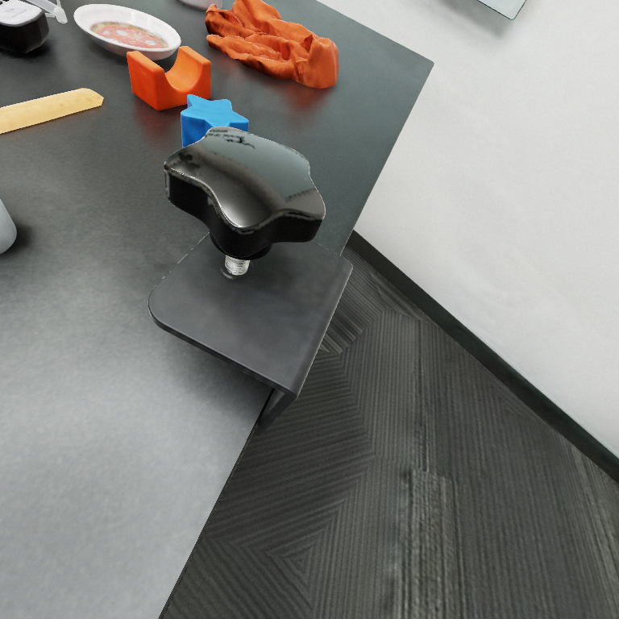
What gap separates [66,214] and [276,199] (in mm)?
156

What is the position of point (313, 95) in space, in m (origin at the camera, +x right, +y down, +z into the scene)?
(0.004, -0.251, 0.354)

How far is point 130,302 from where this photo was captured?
155 mm

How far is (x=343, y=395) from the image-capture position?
1.069 meters

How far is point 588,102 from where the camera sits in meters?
0.732

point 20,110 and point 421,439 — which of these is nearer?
point 20,110

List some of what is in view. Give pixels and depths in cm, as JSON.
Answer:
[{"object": "orange block", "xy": [169, 93], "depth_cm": 24.7}, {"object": "black clamp", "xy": [232, 179], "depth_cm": 8.4}, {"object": "small dish", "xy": [109, 32], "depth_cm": 28.7}, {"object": "orange cloth", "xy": [317, 60], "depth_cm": 34.4}]

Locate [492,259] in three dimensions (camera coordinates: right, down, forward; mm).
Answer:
(650, -176, 1067)

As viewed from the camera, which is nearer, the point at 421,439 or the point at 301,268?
the point at 301,268

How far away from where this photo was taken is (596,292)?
2.999ft

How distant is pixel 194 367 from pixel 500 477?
1308mm

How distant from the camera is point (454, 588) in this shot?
849mm

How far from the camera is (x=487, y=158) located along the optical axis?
92.6cm

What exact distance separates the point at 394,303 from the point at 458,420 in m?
0.536

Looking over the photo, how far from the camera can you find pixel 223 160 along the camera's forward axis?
86 mm

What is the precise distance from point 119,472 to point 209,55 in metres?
0.409

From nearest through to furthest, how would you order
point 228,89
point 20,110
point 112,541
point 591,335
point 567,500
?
point 112,541 < point 20,110 < point 228,89 < point 591,335 < point 567,500

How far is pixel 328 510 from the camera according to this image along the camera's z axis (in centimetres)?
86.6
